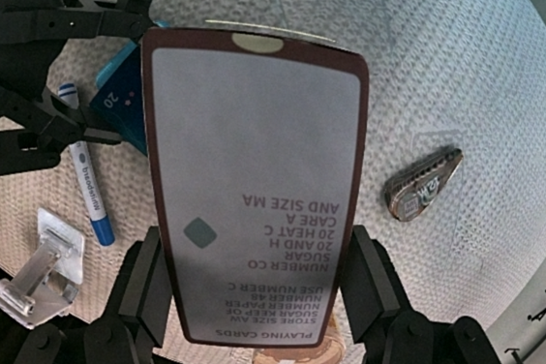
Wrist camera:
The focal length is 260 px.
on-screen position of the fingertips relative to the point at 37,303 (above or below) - above
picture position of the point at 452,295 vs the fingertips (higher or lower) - lower
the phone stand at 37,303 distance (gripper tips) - 24.1 cm
